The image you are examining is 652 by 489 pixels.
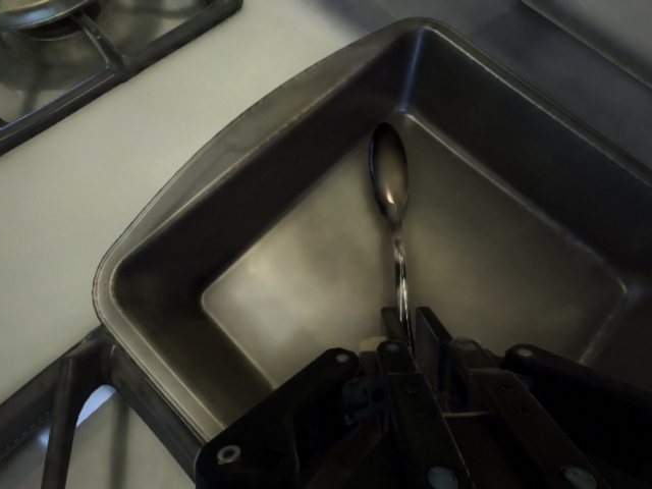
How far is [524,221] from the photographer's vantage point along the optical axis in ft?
0.65

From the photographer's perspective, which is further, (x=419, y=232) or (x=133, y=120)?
(x=133, y=120)

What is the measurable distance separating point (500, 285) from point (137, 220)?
0.18 meters

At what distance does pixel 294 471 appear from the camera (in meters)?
0.07

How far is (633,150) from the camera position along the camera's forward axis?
7.84 inches

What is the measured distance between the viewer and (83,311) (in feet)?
0.67

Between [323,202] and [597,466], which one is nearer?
[597,466]

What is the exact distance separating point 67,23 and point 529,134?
1.191ft

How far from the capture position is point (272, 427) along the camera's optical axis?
3.29 inches

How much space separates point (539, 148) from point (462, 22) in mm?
113

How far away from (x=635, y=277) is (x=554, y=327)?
5.6 centimetres

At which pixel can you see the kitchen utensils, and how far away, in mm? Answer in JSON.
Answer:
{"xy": [381, 151], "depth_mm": 190}

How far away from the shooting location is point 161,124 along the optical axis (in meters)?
0.25

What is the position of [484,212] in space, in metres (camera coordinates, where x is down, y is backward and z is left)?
(-0.020, -0.199, -0.097)

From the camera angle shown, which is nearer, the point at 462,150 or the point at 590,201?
the point at 590,201

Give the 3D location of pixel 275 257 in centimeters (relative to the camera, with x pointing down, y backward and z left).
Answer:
(0.7, -18.7, 2.8)

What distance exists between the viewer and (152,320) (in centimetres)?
13.9

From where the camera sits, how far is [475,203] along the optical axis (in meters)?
0.20
